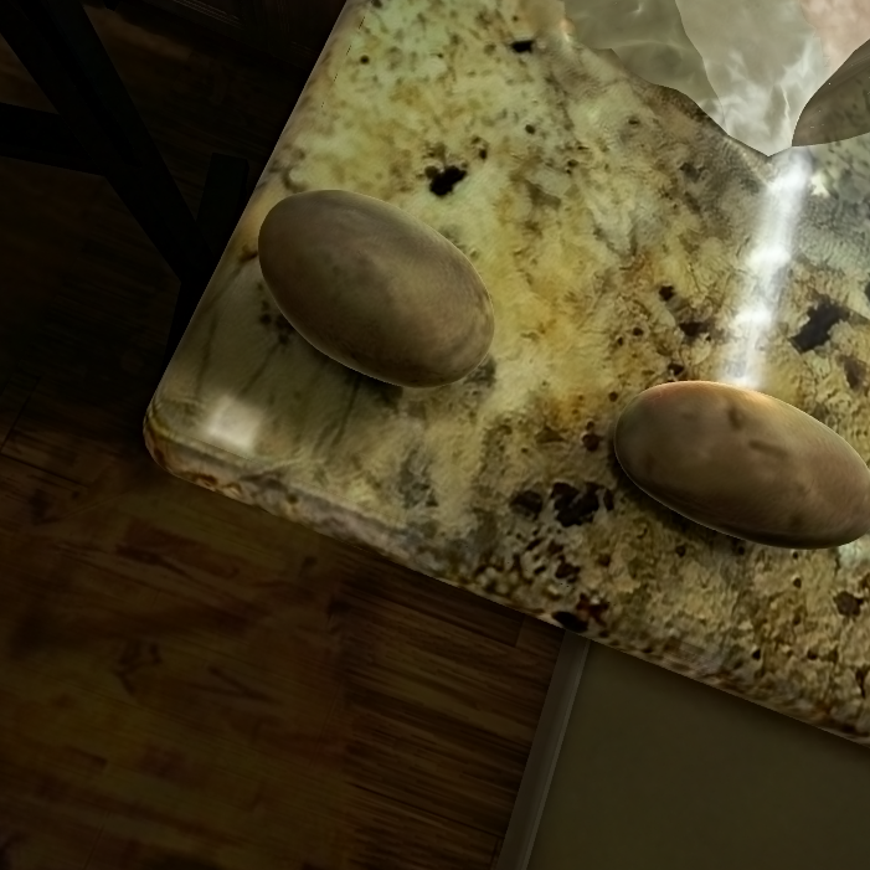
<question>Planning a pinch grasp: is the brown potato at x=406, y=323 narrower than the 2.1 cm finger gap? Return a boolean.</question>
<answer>False</answer>
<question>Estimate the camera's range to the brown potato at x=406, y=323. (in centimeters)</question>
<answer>13.3 cm.</answer>
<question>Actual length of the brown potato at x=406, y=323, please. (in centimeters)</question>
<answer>8.0 cm.</answer>
